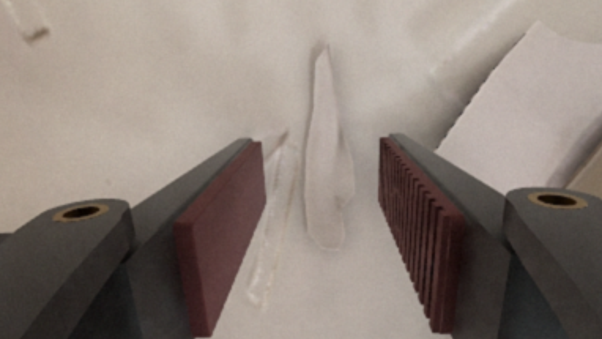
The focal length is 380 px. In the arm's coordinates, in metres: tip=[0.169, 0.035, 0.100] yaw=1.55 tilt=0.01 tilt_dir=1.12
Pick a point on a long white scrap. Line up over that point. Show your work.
Long white scrap: pixel (330, 142)
Where the gripper would land: (320, 153)
Error right in the picture ≈ 0.004 m
Error up in the picture ≈ 0.004 m
Picture right, in the arm's axes = (cos(yaw), sin(yaw)) = (cos(1.55), sin(1.55)) = (0.021, 1.000)
Picture up, in the arm's axes = (-sin(yaw), cos(yaw)) = (-1.000, 0.021)
Move = error right * picture right + error up * picture up = 0.004 * (0.021, 1.000) + 0.004 * (-1.000, 0.021) = (-0.004, 0.004) m
New position = tip + move = (0.169, 0.035) + (-0.004, 0.004) = (0.165, 0.039) m
Distance to move = sqrt((-0.004)^2 + 0.004^2) = 0.006 m
Lined up already (within 0.02 m)? 0.006 < 0.02, so yes
